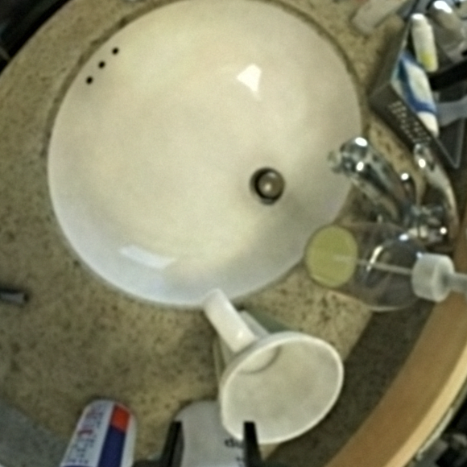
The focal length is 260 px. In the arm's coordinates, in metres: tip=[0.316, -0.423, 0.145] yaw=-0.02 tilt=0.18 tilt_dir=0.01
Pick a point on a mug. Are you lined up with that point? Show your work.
Mug: at (262, 362)
Going straight down, the gripper lands at: (194, 340)
Offset right in the picture ~ 0.069 m
Offset up in the picture ~ -0.028 m
Picture right, in the arm's axes = (cos(yaw), sin(yaw)) = (cos(-0.02), sin(-0.02)) = (1.000, -0.020)
Picture up, in the arm's axes = (-sin(yaw), cos(yaw)) = (0.020, 1.000)
Move = offset right * picture right + offset up * picture up = 0.069 * (1.000, -0.020) + (-0.028) * (0.020, 1.000) = (0.068, -0.029) m
New position = tip + move = (0.316, -0.423) + (0.068, -0.029) = (0.384, -0.452) m
Length of the move = sqrt(0.068**2 + (-0.029)**2) = 0.074 m
Lined up (within 0.02 m)? 0.074 >= 0.02, so no
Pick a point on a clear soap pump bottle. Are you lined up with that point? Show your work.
Clear soap pump bottle: at (386, 257)
Going straight down, the gripper lands at: (194, 340)
Offset right in the picture ~ 0.117 m
Offset up in the picture ~ 0.092 m
Picture right, in the arm's axes = (cos(yaw), sin(yaw)) = (cos(-0.02), sin(-0.02)) = (1.000, -0.020)
Picture up, in the arm's axes = (-sin(yaw), cos(yaw)) = (0.020, 1.000)
Move = offset right * picture right + offset up * picture up = 0.117 * (1.000, -0.020) + 0.092 * (0.020, 1.000) = (0.119, 0.090) m
New position = tip + move = (0.316, -0.423) + (0.119, 0.090) = (0.435, -0.333) m
Length of the move = sqrt(0.119**2 + 0.090**2) = 0.149 m
Lined up (within 0.02 m)? 0.149 >= 0.02, so no
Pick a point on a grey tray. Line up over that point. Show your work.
Grey tray: at (385, 76)
Going straight down, the gripper lands at: (194, 340)
Offset right in the picture ~ 0.224 m
Offset up in the picture ~ 0.306 m
Picture right, in the arm's axes = (cos(yaw), sin(yaw)) = (cos(-0.02), sin(-0.02)) = (1.000, -0.020)
Picture up, in the arm's axes = (-sin(yaw), cos(yaw)) = (0.020, 1.000)
Move = offset right * picture right + offset up * picture up = 0.224 * (1.000, -0.020) + 0.306 * (0.020, 1.000) = (0.230, 0.302) m
New position = tip + move = (0.316, -0.423) + (0.230, 0.302) = (0.546, -0.121) m
Length of the move = sqrt(0.230**2 + 0.302**2) = 0.380 m
Lined up already (within 0.02 m)? 0.380 >= 0.02, so no
